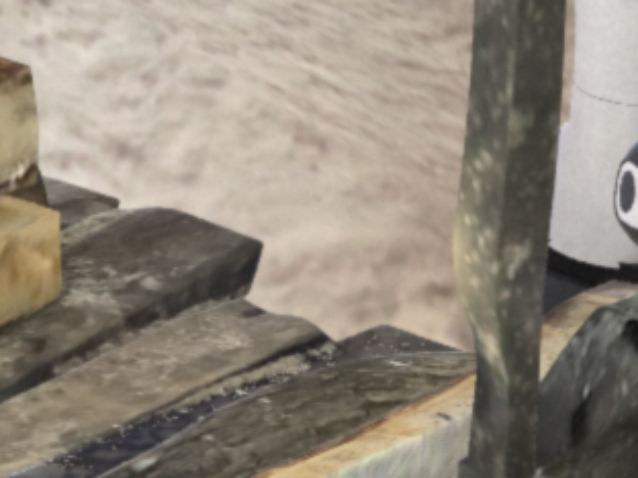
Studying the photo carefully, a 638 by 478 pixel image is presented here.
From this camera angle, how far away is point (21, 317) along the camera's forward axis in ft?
16.064

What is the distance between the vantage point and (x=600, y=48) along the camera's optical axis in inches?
196.29

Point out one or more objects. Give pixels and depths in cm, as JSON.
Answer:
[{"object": "band saw", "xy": [624, 383], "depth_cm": 418.6}]

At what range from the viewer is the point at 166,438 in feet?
15.381

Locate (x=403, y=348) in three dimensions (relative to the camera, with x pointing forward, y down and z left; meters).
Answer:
(4.889, 0.089, -0.069)

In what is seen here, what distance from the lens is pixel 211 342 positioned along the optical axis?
485.3 centimetres

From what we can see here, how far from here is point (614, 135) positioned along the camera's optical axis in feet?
16.413

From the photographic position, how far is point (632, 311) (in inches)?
167.05

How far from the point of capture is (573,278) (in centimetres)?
505.9

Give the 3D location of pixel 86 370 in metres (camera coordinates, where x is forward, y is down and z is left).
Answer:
(4.795, 0.105, 0.185)

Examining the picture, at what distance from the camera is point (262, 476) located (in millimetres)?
4338
